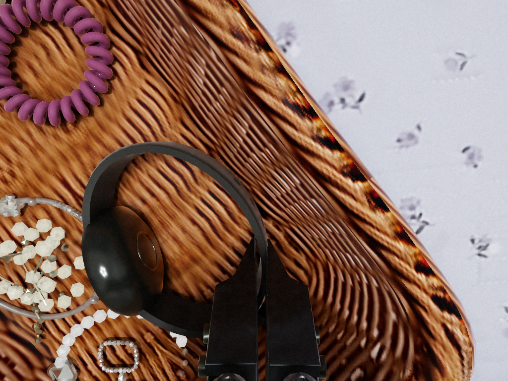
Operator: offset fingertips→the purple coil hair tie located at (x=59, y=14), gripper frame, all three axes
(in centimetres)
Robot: Approximately 7.6 cm left, 8.0 cm up and 3.3 cm forward.
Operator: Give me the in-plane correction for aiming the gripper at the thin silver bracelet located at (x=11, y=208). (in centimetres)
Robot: Shift 10.4 cm left and 0.8 cm up.
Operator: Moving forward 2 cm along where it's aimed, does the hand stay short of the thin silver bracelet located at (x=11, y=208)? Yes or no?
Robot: no
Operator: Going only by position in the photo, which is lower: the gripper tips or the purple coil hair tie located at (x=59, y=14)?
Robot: In the photo, the gripper tips appear lower than the purple coil hair tie located at (x=59, y=14).
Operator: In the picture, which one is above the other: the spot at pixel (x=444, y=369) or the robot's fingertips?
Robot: In the picture, the robot's fingertips are above the spot at pixel (x=444, y=369).
